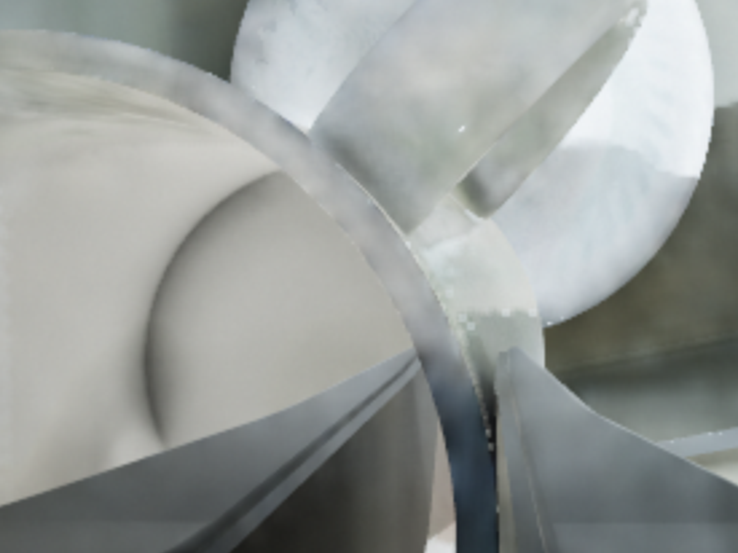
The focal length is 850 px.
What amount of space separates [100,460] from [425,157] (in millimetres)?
113

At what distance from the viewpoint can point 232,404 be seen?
0.185 metres

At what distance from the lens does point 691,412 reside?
0.249m

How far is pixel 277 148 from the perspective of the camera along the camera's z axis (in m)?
0.078

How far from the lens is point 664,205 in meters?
0.300

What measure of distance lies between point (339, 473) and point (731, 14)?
337 millimetres

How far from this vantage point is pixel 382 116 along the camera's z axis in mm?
82

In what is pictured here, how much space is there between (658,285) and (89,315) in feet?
0.811

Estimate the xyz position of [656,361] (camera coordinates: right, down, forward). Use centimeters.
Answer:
(11.5, 3.4, 33.1)

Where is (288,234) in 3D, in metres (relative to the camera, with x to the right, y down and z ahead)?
(-0.015, -0.009, 0.179)

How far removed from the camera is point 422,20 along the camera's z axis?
0.080 m

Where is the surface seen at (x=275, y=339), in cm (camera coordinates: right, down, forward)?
(-1.8, 1.2, 18.2)

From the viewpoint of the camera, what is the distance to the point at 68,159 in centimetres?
12.2

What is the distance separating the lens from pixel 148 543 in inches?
1.36

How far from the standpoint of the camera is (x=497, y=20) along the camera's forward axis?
0.078 metres

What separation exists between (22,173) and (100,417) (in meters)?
0.068

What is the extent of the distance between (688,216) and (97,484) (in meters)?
0.332
